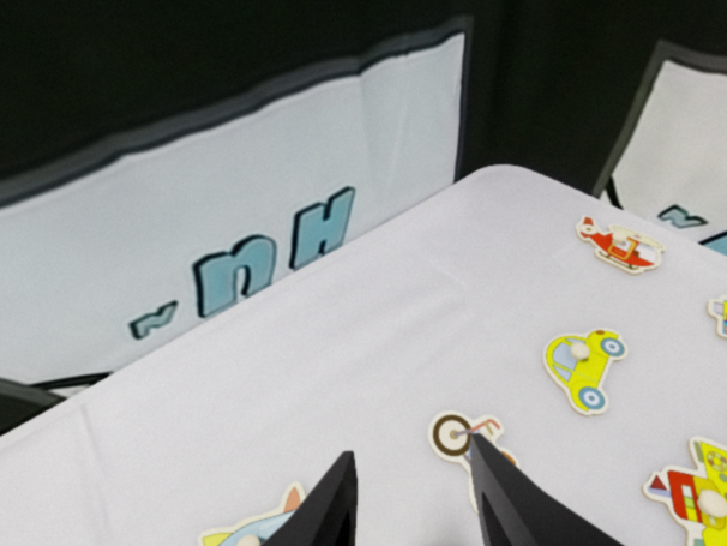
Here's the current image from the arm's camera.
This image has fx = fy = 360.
Say the depth of pixel x=661, y=281. Use inches. Just the number.
Answer: 10.8
How much distance separates the camera from pixel x=607, y=251? Use inches. Just the number.
Answer: 11.9
Pixel x=475, y=180 is how far from the camera? Use inches. Just the number.
Answer: 16.4
In terms of distance to the camera, which is greater: pixel x=342, y=381 or pixel x=312, y=492?
Answer: pixel x=342, y=381
I'm trying to figure out if pixel x=4, y=472 or pixel x=317, y=545 is closer to the camera. Which?
Answer: pixel x=317, y=545
